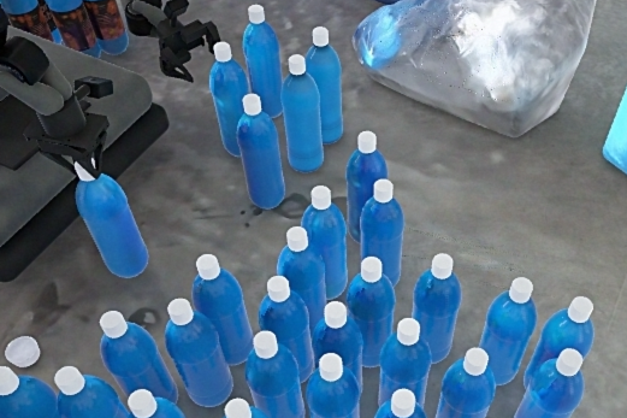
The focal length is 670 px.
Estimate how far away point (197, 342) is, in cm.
96.8
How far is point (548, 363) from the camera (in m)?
0.95
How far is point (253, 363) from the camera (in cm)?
93.5
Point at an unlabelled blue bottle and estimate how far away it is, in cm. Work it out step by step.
Pixel: (561, 394)
Opposite edges: (527, 387), (573, 410)
Span in the image = √((573 - 527)² + (410 - 387)²) = 51 px
Real span ≈ 7.3 cm
Depth = focal length · real span / span in the image = 670 · 7.3 / 51 = 95.9 cm
